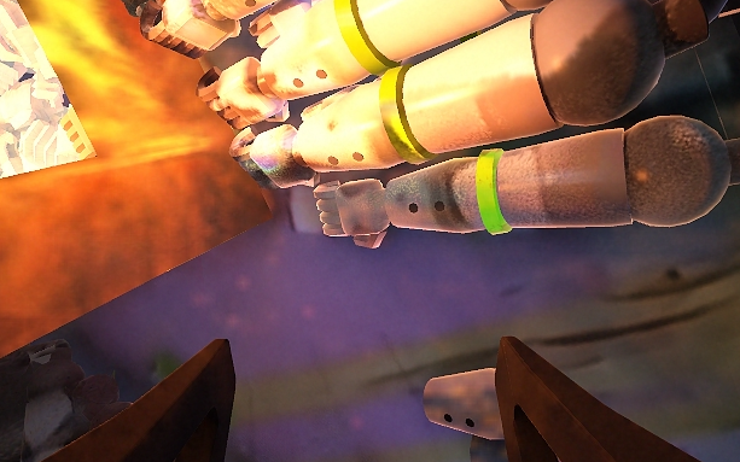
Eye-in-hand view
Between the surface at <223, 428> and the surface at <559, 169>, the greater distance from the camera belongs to the surface at <559, 169>.
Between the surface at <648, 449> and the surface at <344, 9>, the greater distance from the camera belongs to the surface at <344, 9>.
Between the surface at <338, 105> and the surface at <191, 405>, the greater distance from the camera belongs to the surface at <338, 105>.
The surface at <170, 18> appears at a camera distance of 20 centimeters.
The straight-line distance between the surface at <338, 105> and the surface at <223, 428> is 11 centimeters.
